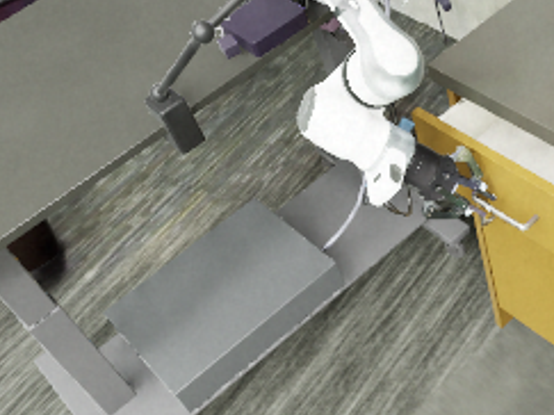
<question>What depth would a depth sensor at the camera report for the surface at column 185, row 108? Measure in cm. A rough figure will do. Write numbers in words.</question>
<answer>one hundred fifty-four centimetres</answer>
<question>What's the z-distance of the surface at column 381, row 131 from the camera? Measure in cm. A rough figure will do. Write numbers in words.</question>
<answer>one hundred thirty-eight centimetres</answer>
<question>Depth check: is the surface at column 110, row 71 in front of the surface at column 454, row 224 from the camera's point of view? (Y/N)</question>
<answer>Y</answer>
